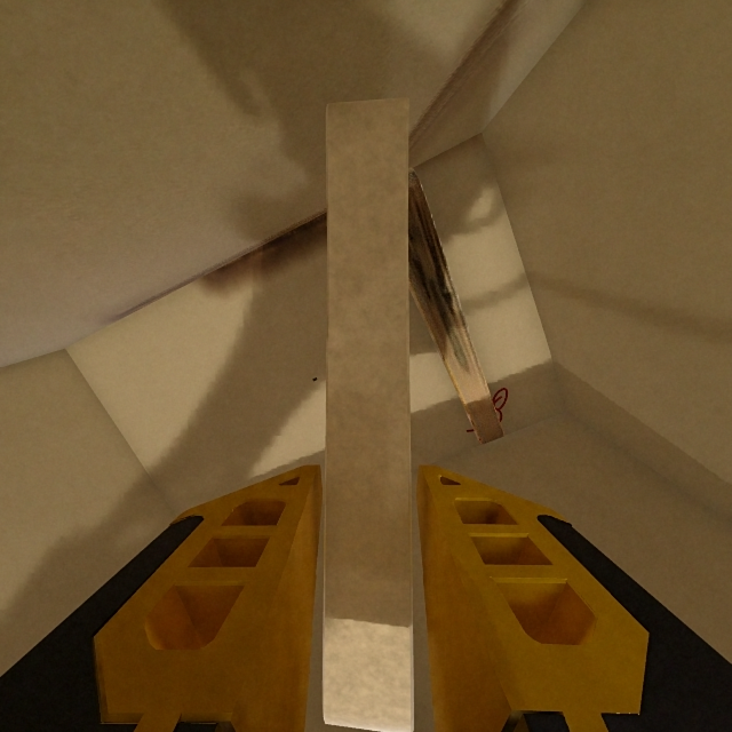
In this image, the brown tapered stick near 430,253 sits on the gripper's right.
In the eye-in-hand camera, the up/down gap between the gripper's aim and the brown tapered stick near 430,253 is 0.050 metres up.
The approach-axis offset between the TCP and the brown tapered stick near 430,253 is 0.123 metres.
